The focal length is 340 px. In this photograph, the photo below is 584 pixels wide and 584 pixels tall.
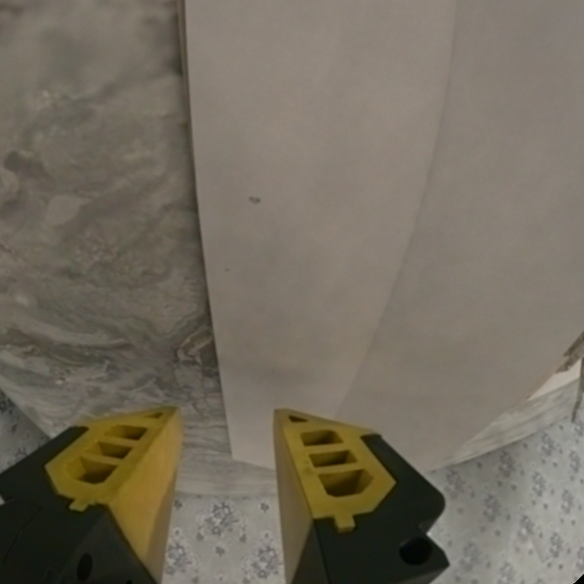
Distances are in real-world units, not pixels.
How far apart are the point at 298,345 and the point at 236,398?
0.199 feet

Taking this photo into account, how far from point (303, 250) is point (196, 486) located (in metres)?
0.363

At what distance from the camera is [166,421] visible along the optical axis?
0.093 meters

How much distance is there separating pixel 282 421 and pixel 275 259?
5.0 cm

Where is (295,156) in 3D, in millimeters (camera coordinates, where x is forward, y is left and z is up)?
(65, -1, 27)

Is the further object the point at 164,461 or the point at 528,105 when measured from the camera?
the point at 164,461

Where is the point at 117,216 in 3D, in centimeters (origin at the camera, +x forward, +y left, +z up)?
(8.3, 4.8, 1.9)

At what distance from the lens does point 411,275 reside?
0.080m

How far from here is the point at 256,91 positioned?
0.056m

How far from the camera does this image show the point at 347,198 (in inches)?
2.74

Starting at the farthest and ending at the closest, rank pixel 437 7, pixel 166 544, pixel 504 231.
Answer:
pixel 166 544
pixel 504 231
pixel 437 7

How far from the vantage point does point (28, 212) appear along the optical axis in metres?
0.077

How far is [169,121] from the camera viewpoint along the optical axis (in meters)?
0.066

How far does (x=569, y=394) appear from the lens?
1.151ft

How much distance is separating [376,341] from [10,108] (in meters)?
0.122

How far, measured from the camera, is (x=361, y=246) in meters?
0.078

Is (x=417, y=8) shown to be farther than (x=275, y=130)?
No

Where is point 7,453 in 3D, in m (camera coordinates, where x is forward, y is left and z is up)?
(0.236, 0.273, -0.188)

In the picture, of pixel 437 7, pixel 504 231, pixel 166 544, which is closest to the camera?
pixel 437 7

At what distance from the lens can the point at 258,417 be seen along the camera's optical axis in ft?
0.544

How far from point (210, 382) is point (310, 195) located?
110 millimetres

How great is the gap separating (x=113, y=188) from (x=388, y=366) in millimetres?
97

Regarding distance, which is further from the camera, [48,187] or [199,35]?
[48,187]
